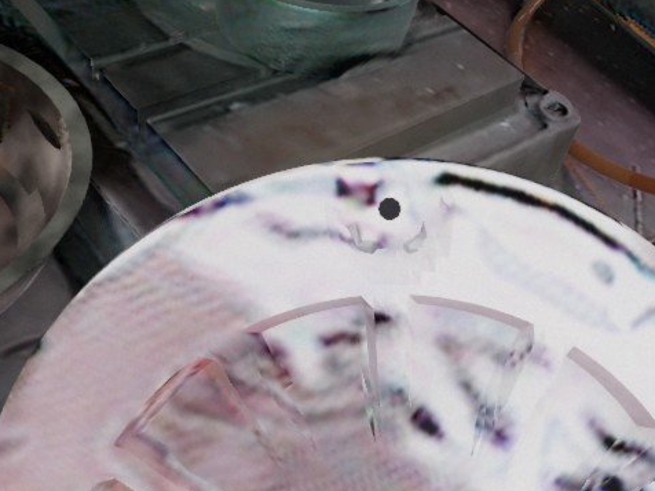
Q: Measured from the camera, is pixel (524, 462) farther than pixel (315, 145)?
A: no
Q: Measured from the camera, is pixel (647, 255) farther than pixel (218, 80)?
A: no
Q: Report the point-to-point distance between pixel (218, 80) and pixel (647, 255). In centimetres, please.
A: 35.9
Q: Please report the distance between the lens and pixel (493, 352). In centimetres, please.
A: 12.4
